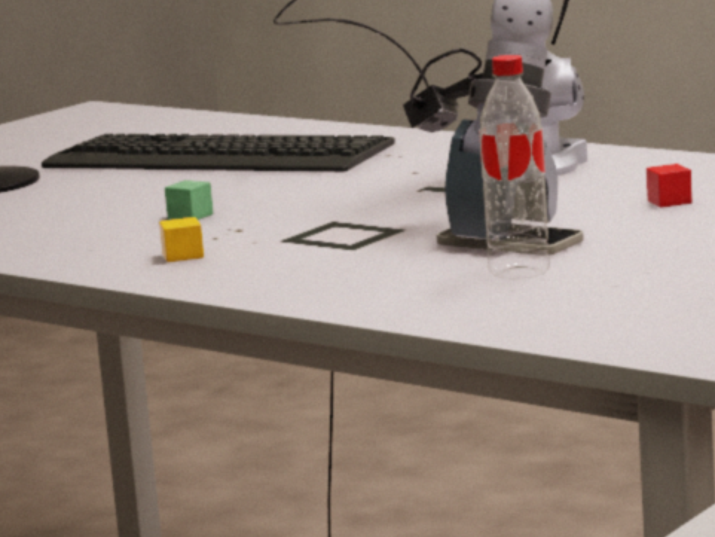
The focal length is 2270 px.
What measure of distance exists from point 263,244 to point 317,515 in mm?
1356

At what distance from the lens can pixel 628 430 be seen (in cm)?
412.2

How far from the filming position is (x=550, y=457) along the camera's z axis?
4.014m

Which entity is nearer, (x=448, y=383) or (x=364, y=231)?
(x=448, y=383)

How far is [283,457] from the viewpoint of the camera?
4126 mm

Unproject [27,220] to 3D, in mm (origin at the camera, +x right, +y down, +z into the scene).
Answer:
(-400, -58, 2752)

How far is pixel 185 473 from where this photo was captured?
4.080m

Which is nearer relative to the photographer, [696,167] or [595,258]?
[595,258]

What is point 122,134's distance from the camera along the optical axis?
10.410 feet

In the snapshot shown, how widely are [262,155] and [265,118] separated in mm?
325

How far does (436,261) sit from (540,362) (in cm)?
37.5

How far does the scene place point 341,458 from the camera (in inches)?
161.15

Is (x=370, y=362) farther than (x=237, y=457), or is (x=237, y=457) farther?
(x=237, y=457)

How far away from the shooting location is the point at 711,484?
2.055 m

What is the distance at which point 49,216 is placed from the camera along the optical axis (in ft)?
9.078

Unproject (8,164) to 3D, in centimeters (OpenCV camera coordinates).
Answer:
(-47.7, -14.2, 310.3)

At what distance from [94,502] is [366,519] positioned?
511mm
